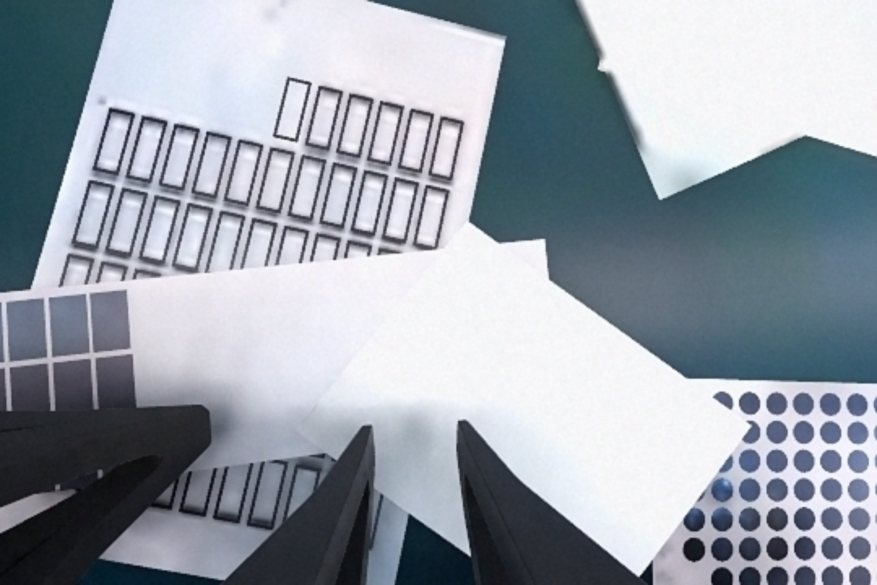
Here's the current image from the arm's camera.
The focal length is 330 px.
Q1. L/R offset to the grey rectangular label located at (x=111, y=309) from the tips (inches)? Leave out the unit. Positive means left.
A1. 4.7

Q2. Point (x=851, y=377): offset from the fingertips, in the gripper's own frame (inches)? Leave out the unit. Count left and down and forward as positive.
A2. (-7.8, 0.4, 1.3)

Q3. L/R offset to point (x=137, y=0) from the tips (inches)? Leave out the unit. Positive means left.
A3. 4.5

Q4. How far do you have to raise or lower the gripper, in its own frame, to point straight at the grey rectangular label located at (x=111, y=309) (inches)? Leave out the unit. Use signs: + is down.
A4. -1.0

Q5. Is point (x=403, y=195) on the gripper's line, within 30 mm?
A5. Nope

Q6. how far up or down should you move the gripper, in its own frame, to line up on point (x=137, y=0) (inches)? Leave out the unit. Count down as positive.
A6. -5.7

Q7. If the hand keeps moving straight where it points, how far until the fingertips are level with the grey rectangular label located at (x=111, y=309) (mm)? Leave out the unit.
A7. 47

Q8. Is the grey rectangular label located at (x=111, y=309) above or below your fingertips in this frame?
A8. Above

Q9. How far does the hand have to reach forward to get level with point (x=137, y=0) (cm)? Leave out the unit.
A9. 10.4

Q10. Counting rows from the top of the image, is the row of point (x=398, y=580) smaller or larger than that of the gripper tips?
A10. Larger

